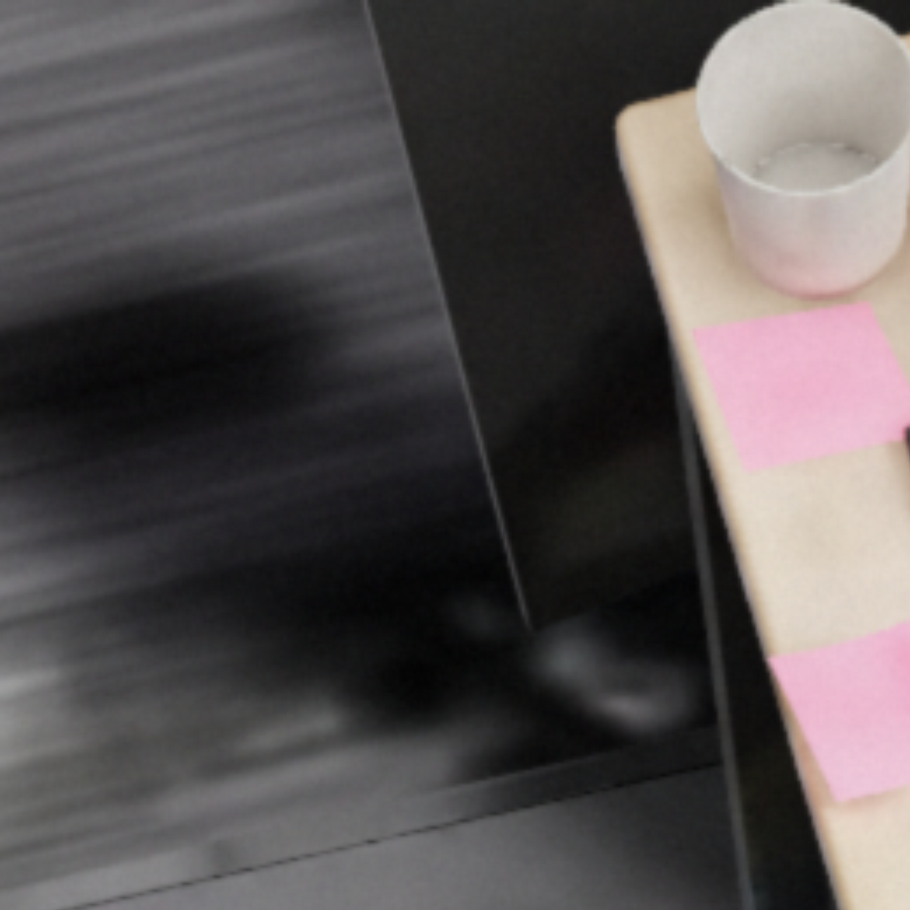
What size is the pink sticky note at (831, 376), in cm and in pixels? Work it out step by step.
Real size ≈ 8.5 cm
Edge pixels: (718, 401), (898, 362)
Apparent size = √((898 - 718)² + (401 - 362)²) = 184 px
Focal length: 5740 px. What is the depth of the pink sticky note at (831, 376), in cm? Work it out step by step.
Distance = focal length · real size / apparent size = 5740 · 8.5 / 184 = 265.2 cm
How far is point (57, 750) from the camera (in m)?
3.721
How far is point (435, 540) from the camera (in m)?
3.768
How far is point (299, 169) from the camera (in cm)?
390.0
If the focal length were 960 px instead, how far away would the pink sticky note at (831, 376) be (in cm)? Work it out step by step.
Distance = focal length · real size / apparent size = 960 · 8.5 / 184 = 44.3 cm
